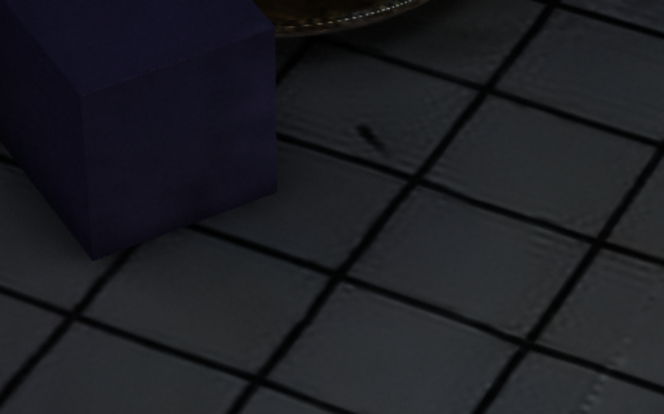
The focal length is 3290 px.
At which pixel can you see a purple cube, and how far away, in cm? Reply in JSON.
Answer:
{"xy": [134, 22], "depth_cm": 76.0}

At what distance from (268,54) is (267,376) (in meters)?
0.076

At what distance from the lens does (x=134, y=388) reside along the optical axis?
2.445ft

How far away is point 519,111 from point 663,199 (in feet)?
0.151

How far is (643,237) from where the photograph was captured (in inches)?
30.78

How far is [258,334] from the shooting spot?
758 mm

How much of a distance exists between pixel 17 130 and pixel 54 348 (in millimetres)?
64

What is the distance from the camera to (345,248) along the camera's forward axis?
0.779 meters

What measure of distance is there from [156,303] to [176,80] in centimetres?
5.3

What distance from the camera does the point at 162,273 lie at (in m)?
0.773

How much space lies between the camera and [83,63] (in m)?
0.749

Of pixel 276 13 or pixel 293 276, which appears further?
pixel 276 13

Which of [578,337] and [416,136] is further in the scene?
[416,136]

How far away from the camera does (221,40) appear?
2.477 feet

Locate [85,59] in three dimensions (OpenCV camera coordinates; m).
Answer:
(-0.056, -0.034, 0.750)

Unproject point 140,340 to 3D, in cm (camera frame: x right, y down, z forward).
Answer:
(-4.4, 3.1, 75.7)

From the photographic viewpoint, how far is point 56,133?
0.766 metres

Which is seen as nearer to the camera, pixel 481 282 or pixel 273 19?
pixel 481 282
